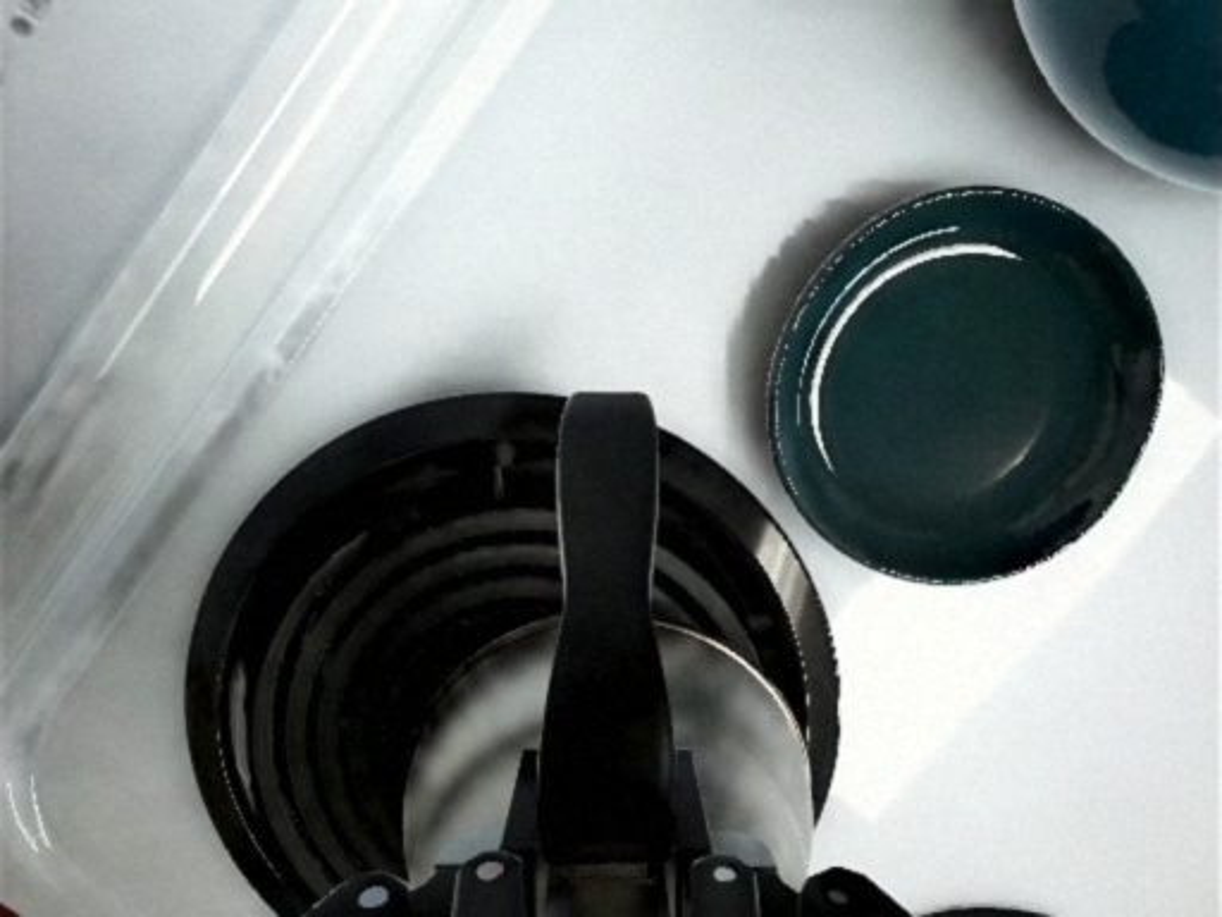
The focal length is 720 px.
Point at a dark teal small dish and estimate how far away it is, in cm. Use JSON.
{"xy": [912, 371], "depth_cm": 25.3}
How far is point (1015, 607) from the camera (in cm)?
27.0
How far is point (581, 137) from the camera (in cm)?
24.7
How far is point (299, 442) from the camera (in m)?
0.262
